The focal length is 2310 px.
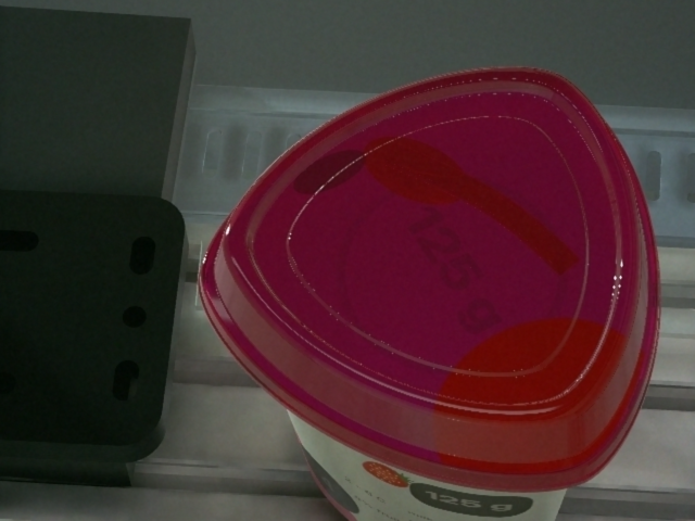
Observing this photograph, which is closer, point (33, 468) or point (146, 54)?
point (33, 468)

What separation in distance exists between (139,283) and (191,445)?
0.143 ft

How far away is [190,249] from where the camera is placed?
61.7 cm

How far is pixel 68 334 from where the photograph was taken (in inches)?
22.62

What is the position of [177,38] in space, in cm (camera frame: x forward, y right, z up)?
(62.6, -4.6, 6.0)

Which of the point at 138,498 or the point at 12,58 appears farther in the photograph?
the point at 12,58

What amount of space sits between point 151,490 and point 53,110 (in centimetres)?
10.8

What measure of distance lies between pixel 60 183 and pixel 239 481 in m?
0.091

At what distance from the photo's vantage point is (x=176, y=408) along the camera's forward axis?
59.3 cm

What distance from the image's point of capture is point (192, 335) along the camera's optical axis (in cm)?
60.3

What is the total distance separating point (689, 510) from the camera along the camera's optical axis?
58.4 cm

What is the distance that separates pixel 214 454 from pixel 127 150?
85 mm

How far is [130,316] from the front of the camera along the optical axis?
0.581 metres

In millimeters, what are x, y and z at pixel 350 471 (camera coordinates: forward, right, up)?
(533, 1, -49)

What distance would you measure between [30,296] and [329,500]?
0.298 feet

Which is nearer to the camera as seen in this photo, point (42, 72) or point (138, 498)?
point (138, 498)

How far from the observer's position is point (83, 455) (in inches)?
22.27

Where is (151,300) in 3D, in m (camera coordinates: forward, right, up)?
(0.578, -0.049, -0.010)

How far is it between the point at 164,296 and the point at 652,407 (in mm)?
130

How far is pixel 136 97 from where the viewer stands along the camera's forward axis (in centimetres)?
61.7

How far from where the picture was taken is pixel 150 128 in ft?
2.007
